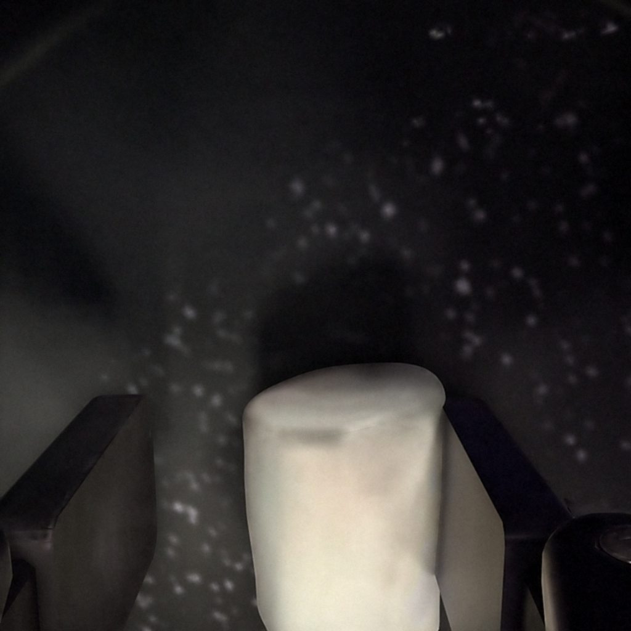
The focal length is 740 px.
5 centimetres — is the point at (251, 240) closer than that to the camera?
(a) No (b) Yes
(a) No
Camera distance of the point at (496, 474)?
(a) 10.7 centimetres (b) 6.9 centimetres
(b) 6.9 centimetres
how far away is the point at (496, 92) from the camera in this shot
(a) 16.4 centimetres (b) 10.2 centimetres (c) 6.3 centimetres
(b) 10.2 centimetres
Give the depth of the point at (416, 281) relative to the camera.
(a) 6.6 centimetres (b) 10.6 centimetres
(b) 10.6 centimetres
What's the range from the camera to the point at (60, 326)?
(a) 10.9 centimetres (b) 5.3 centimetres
(a) 10.9 centimetres
